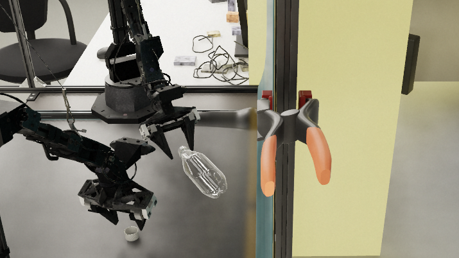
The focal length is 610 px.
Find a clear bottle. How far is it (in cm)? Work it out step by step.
Position in the image: (212, 183)
Opposite edges: (190, 179), (211, 162)
Apparent size = √((211 − 190)² + (179 − 162)²) = 27 px
Real size ≈ 6.4 cm
Distance = focal length × real size / apparent size = 610 × 6.4 / 27 = 144.6 cm
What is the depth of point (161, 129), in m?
1.54
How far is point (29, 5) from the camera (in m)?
2.88
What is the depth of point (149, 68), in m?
1.57
